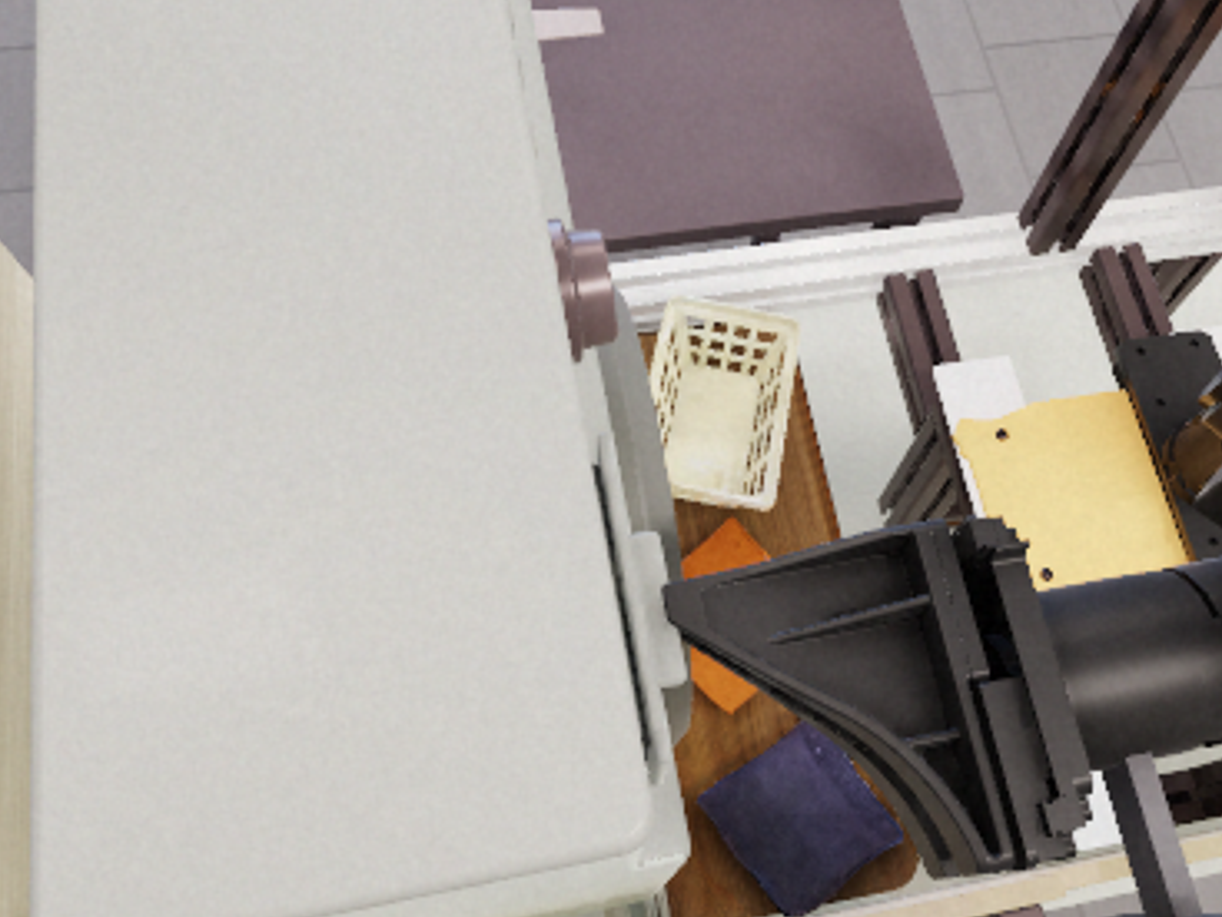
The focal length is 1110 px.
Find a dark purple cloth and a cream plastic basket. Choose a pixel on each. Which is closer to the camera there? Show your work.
Dark purple cloth: pixel (801, 825), depth ≈ 72.8 cm
Cream plastic basket: pixel (715, 450), depth ≈ 83.1 cm
Depths: 72.8 < 83.1
Closer to the camera: dark purple cloth
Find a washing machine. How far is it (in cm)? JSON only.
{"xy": [330, 765], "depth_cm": 26.7}
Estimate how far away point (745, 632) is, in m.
0.33
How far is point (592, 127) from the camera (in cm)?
109.1
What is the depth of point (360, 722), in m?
0.27
